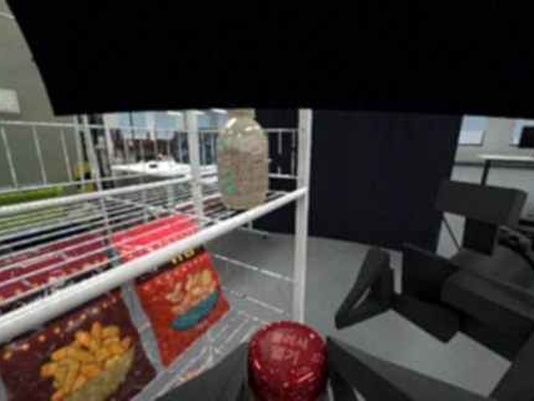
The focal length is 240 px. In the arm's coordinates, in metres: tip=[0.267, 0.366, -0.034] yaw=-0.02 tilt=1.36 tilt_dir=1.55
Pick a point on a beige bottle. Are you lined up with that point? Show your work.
Beige bottle: pixel (251, 177)
Where the gripper would land if lowered straight down: (285, 394)
Gap right in the picture ~ -0.029 m
Gap up in the picture ~ 0.177 m
Picture right, in the arm's axes = (cos(yaw), sin(yaw)) = (cos(-0.02), sin(-0.02)) = (1.000, -0.020)
Picture up, in the arm's axes = (-sin(yaw), cos(yaw)) = (0.020, 1.000)
Move = gap right * picture right + gap up * picture up = -0.029 * (1.000, -0.020) + 0.177 * (0.020, 1.000) = (-0.025, 0.178) m
Goal = tip + move = (0.267, 0.366) + (-0.025, 0.178) = (0.242, 0.544) m
Length of the move = sqrt((-0.025)**2 + 0.178**2) = 0.180 m
Lined up (within 0.02 m)? 0.180 >= 0.02, so no
